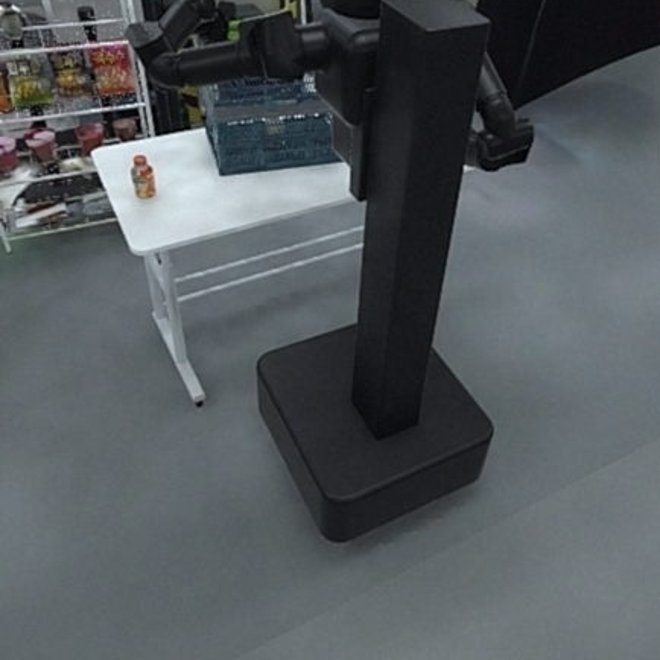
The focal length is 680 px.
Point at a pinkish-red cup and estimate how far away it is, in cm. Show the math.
Pixel: (41, 149)
Opposite edges: (38, 128), (42, 164)
Size in the image = √((42 − 38)² + (164 − 128)²) = 36 px
Real size ≈ 15.4 cm
Distance from the camera = focal length × real size / size in the image = 680 × 15.4 / 36 = 290.9 cm
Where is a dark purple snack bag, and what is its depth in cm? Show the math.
Pixel: (70, 67)
Opposite edges: (54, 78), (87, 69)
Size in the image = √((87 − 54)² + (78 − 69)²) = 34 px
Real size ≈ 13.5 cm
Distance from the camera = focal length × real size / size in the image = 680 × 13.5 / 34 = 270.0 cm
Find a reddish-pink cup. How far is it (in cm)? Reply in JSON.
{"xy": [88, 145], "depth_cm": 299.6}
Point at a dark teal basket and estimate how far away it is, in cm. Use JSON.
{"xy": [297, 152], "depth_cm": 226.7}
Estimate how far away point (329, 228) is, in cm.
332.0
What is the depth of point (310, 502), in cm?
201.1
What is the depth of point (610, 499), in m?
2.262
